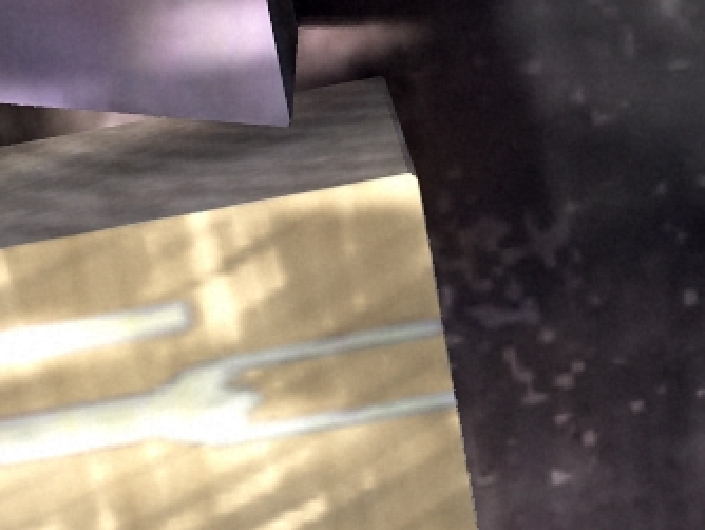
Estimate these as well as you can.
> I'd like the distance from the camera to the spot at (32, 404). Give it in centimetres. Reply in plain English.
The distance from the camera to the spot at (32, 404) is 14.1 centimetres.
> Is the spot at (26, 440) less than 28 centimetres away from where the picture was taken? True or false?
True.
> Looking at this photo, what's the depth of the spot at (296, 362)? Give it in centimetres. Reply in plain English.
Along the camera's viewing axis, the spot at (296, 362) is 14.1 centimetres out.
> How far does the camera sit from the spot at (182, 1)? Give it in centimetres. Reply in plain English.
In camera coordinates, the spot at (182, 1) has a depth of 15.0 centimetres.
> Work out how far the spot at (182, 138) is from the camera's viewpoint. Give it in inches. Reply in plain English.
Relative to the camera, the spot at (182, 138) sits at a depth of 6.5 inches.
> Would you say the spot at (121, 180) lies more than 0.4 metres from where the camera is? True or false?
False.
